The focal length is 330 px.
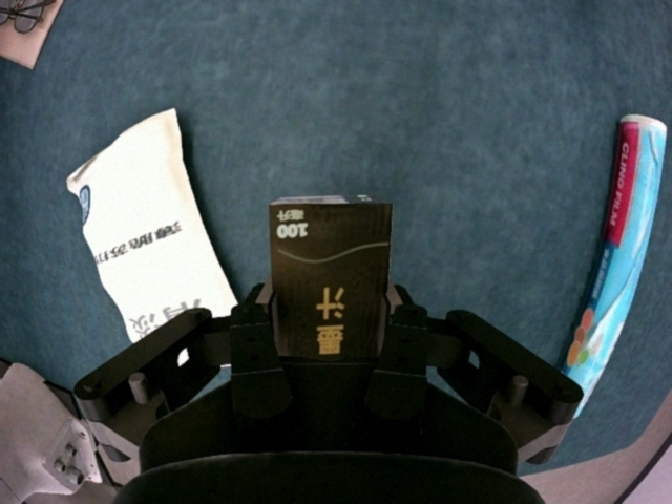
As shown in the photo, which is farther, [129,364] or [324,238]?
[324,238]

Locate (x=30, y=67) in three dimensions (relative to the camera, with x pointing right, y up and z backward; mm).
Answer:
(-284, 172, -173)

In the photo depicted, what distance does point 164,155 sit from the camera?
0.623 ft

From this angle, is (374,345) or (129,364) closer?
(129,364)

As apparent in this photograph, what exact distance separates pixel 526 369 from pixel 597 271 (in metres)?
0.238

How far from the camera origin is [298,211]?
123 millimetres

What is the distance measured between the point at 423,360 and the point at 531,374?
0.032m

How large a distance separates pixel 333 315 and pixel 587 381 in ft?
0.912

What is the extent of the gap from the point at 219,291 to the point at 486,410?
186 mm

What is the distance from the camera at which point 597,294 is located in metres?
0.225

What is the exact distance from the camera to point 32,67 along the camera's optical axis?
6.83 inches

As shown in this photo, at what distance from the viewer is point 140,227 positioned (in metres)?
0.194

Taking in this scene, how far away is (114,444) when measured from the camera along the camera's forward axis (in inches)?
2.41

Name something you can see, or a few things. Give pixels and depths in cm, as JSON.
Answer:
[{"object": "white soft pack", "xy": [166, 270], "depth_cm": 20.4}, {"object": "blue plastic wrap roll", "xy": [609, 275], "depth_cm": 21.4}]

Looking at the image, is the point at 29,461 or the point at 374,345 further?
the point at 29,461

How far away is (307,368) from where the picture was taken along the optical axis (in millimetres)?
83

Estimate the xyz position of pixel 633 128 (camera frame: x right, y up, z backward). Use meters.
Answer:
(0.250, 0.104, -0.179)

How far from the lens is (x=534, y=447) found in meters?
0.061
